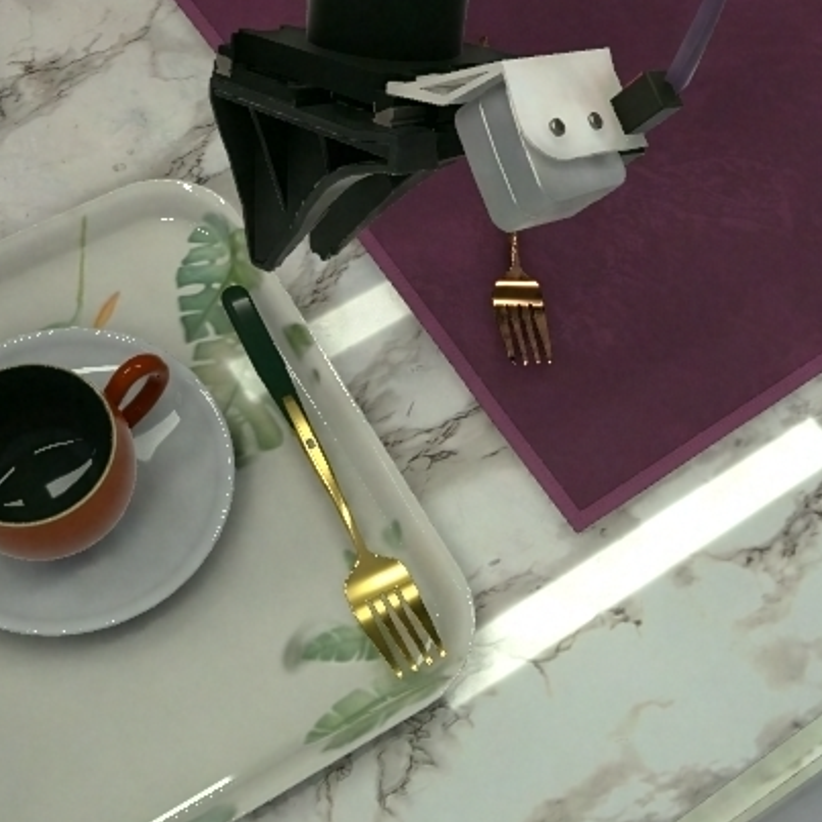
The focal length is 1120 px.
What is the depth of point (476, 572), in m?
0.54
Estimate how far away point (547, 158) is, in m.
0.33
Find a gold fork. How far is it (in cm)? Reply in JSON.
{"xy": [247, 321], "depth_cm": 56.7}
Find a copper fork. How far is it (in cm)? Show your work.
Location: (502, 294)
Opposite edges: (493, 304), (542, 294)
Span in the image = sqrt((542 - 493)^2 + (304 - 294)^2) = 50 px
Real span: about 2.7 cm
Distance from the camera = focal length * real span / span in the image = 1120 * 2.7 / 50 = 60.5 cm
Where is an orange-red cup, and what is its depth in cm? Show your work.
Location: (19, 480)
Opposite edges: (48, 363), (63, 556)
Span in the image = sqrt((63 - 48)^2 + (556 - 363)^2) = 194 px
Real span: about 8.4 cm
Distance from the camera = focal length * real span / span in the image = 1120 * 8.4 / 194 = 48.5 cm
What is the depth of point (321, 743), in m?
0.49
